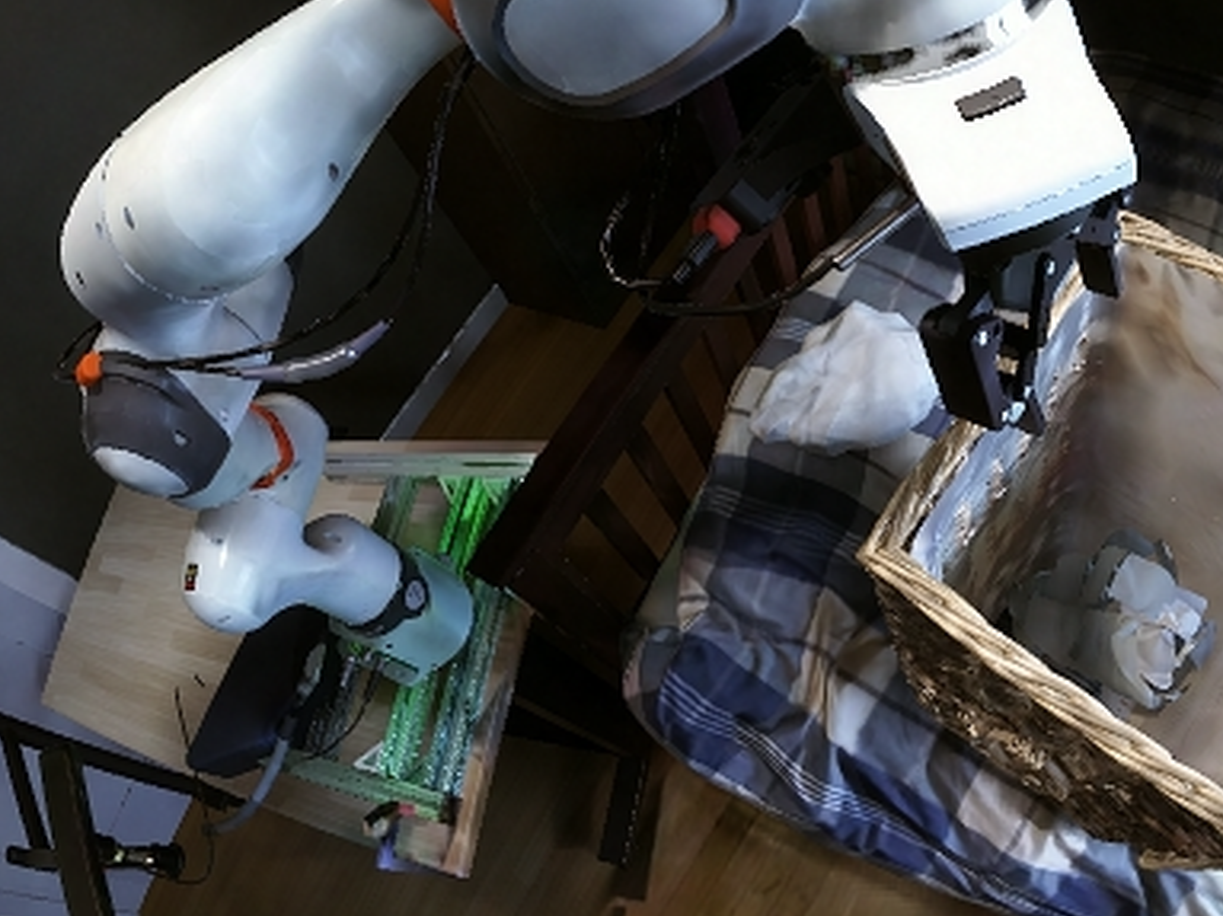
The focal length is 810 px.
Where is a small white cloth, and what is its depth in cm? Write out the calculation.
Position in the image: (819, 397)
Edges: (802, 350), (892, 440)
Apparent span = sqrt((892 - 802)**2 + (440 - 350)**2) = 127 px
Physical span ~ 17.2 cm
Distance from the camera = focal length * physical span / apparent span = 810 * 17.2 / 127 = 109.7 cm
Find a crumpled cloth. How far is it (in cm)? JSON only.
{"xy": [1074, 608], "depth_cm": 78.9}
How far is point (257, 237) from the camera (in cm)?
31.3
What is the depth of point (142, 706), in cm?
119.7
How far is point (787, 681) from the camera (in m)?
0.971
